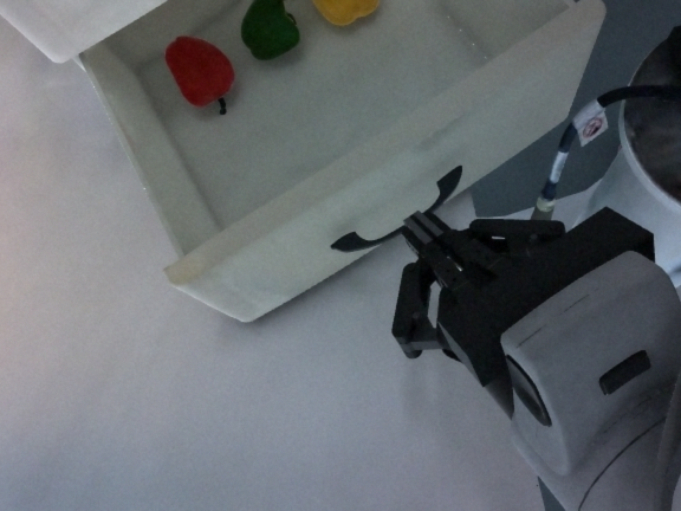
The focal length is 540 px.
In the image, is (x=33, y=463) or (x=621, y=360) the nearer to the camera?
(x=621, y=360)

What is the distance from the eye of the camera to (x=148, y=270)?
59.5 centimetres

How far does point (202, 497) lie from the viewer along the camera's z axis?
20.24 inches

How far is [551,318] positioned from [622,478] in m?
0.07

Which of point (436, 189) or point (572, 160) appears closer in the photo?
point (436, 189)

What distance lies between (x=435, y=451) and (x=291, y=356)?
0.16 meters

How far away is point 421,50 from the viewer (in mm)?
585

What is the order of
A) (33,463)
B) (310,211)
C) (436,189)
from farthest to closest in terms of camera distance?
1. (33,463)
2. (436,189)
3. (310,211)

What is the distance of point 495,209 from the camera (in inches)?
51.56

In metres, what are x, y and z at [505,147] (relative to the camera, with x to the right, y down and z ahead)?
(0.154, -0.101, 0.511)

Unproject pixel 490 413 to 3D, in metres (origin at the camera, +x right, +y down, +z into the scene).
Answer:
(0.134, 0.142, 0.488)

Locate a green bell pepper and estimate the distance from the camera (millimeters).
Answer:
(272,31), 574 millimeters

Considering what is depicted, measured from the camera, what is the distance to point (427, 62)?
0.58 m

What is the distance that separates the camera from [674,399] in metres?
0.17

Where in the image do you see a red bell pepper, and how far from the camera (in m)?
(194, 56), 0.573 m

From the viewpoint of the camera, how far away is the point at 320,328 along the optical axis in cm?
53.9

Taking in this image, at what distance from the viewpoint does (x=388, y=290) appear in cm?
53.7

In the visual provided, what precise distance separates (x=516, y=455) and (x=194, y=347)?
0.33m

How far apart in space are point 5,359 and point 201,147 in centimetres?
32.9
